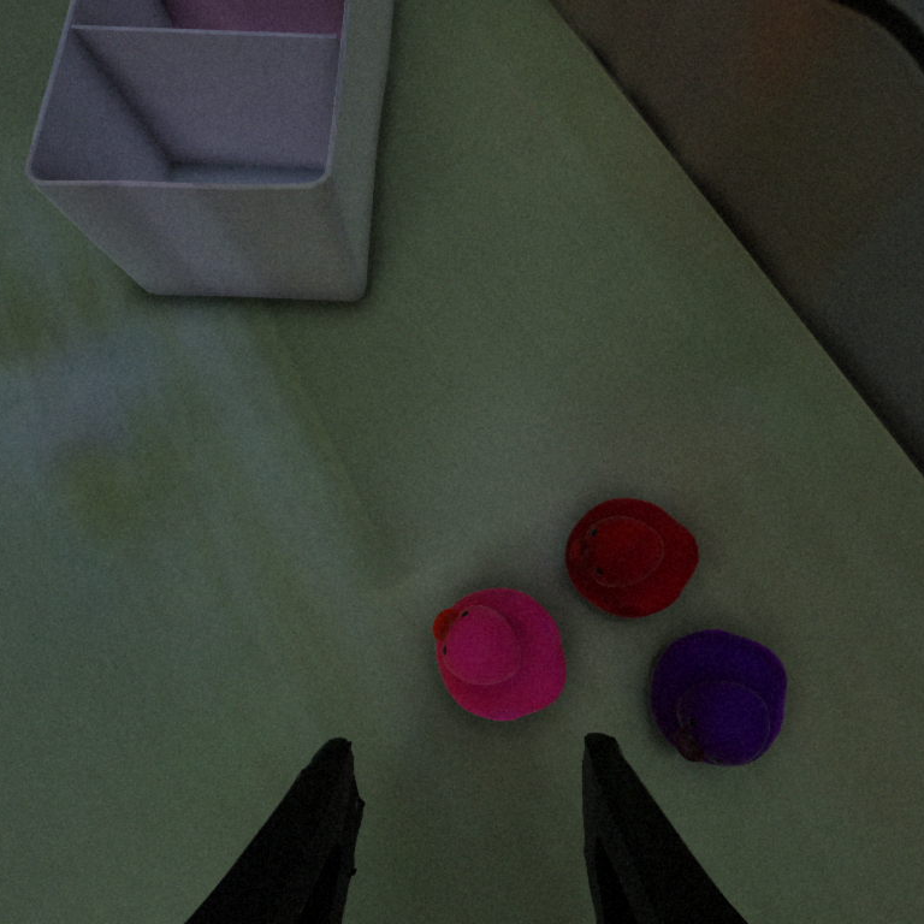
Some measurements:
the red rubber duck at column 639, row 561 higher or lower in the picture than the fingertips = higher
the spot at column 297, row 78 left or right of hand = left
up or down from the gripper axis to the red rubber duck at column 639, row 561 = down
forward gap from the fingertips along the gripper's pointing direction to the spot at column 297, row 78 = 8.3 inches
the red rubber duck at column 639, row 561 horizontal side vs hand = right
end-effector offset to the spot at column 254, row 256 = 3.7 inches left; 3.0 inches up; 7.1 inches forward
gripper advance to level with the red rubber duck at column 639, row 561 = 3.4 inches
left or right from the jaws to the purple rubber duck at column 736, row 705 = right
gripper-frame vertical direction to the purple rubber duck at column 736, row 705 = down
